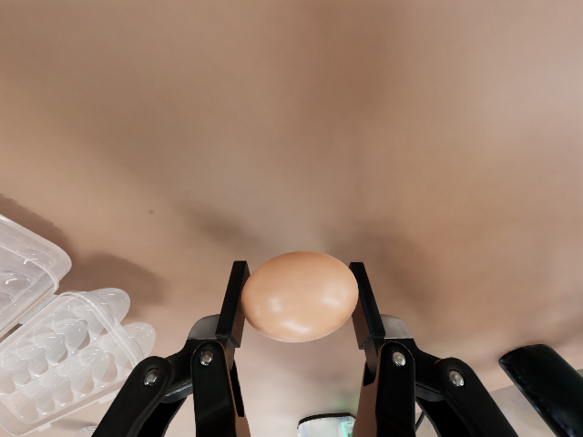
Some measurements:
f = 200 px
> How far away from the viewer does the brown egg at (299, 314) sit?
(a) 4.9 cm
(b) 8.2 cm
(b)
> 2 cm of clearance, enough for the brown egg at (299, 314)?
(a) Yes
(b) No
(b)
